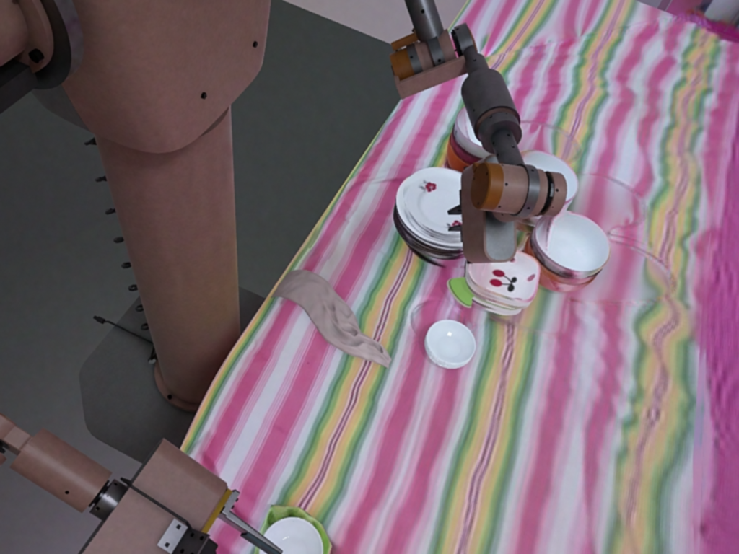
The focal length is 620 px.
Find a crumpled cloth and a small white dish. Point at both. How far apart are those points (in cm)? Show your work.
Crumpled cloth: pixel (296, 290), depth ≈ 99.6 cm
Small white dish: pixel (442, 343), depth ≈ 97.2 cm
Gap across the image ≈ 24.7 cm
Depth gap = 99.6 - 97.2 = 2.4 cm
Straight-line distance = sqrt(gap across the image^2 + depth gap^2) = sqrt(24.7^2 + 2.4^2) = 24.8 cm
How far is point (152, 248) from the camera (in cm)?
90.8
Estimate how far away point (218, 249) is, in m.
0.96
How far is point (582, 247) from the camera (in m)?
1.09
